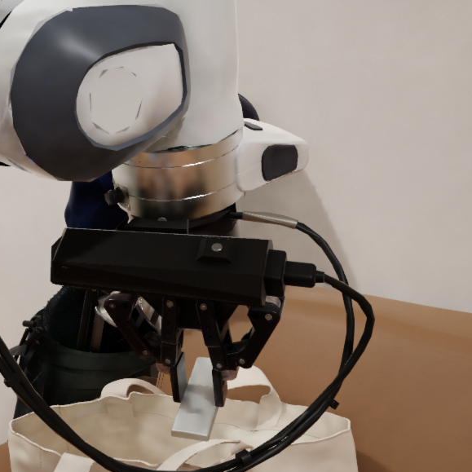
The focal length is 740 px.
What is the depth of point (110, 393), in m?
0.794
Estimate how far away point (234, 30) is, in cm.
42.5
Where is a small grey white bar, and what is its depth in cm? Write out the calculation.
Location: (191, 415)
Opposite edges: (183, 394), (215, 405)
Span in pixels = √((215 - 183)² + (405 - 394)²) = 34 px
Actual span ≈ 2.9 cm
Depth = focal length × actual span / span in pixels = 740 × 2.9 / 34 = 63.1 cm
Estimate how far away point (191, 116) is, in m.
0.430
